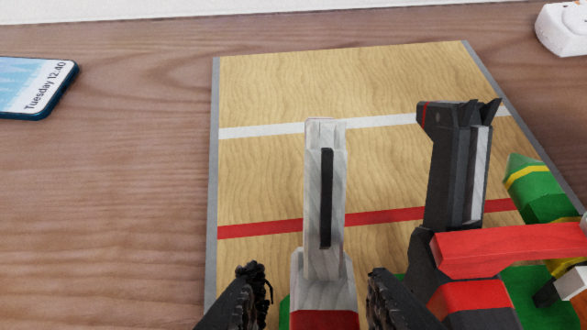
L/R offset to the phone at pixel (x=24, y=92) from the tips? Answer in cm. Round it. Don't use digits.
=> Twenty-five centimetres to the left
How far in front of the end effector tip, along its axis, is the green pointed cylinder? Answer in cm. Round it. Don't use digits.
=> Seven centimetres
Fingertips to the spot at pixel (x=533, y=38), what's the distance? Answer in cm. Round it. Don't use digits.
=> Forty-three centimetres
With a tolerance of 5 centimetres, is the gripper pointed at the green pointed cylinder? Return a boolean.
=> False
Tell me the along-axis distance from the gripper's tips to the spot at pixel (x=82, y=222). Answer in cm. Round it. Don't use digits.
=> Fourteen centimetres
